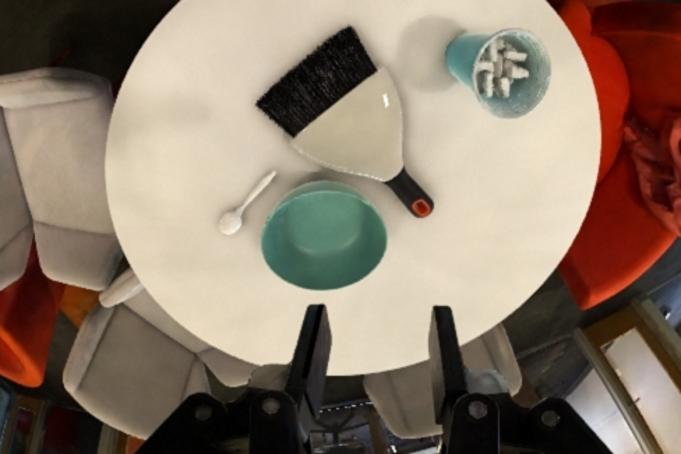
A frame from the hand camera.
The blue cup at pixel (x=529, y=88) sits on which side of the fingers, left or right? In the photo, the blue cup is found to the right of the gripper.
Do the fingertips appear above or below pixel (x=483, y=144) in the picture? The fingertips appear below pixel (x=483, y=144) in the picture.
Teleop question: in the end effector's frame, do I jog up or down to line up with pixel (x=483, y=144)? In the gripper's frame, pointing straight at pixel (x=483, y=144) requires the gripper to move down.
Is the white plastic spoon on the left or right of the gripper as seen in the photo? Relative to the gripper, the white plastic spoon is on the left.
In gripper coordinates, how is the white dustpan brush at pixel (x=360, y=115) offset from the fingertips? In the end effector's own frame, reaching the white dustpan brush takes a move of 29 millimetres left, 31 millimetres up and 290 millimetres forward.
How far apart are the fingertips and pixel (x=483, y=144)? The distance from the fingertips to pixel (x=483, y=144) is 400 millimetres.
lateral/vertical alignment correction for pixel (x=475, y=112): To point right at pixel (x=475, y=112), I need to shift 125 millimetres right and 27 millimetres up.
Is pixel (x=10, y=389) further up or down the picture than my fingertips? In the picture, pixel (x=10, y=389) appears further down.
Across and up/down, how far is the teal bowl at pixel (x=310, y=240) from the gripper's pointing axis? The alignment correction needed for the teal bowl at pixel (x=310, y=240) in the gripper's frame is 117 millimetres left and 163 millimetres down.
